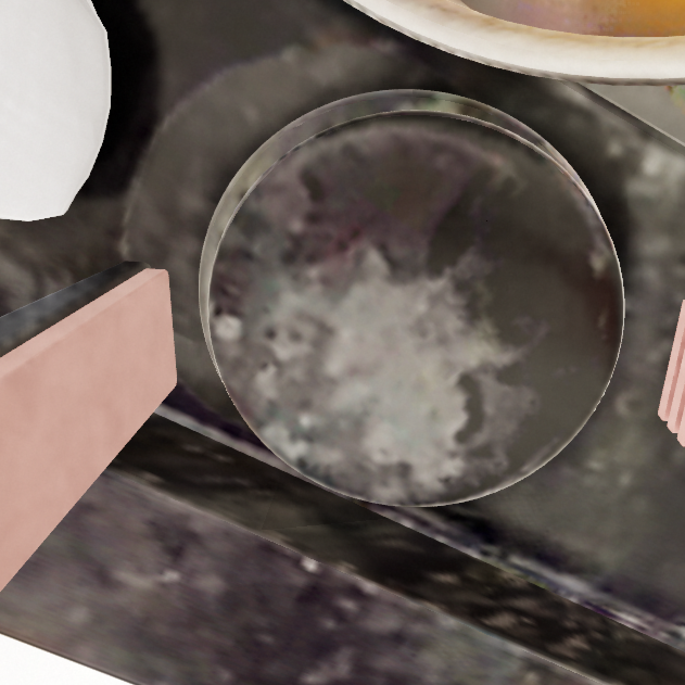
the point at [403, 92] offset from the fingertips along pointing direction: 0.6 centimeters
gripper-frame offset to the point at [565, 604]: 3.4 centimeters right / 7.3 centimeters down / 1.1 centimeters forward
in-plane offset from the gripper axis to the point at [403, 92]: 0.3 centimeters left / 3.7 centimeters up
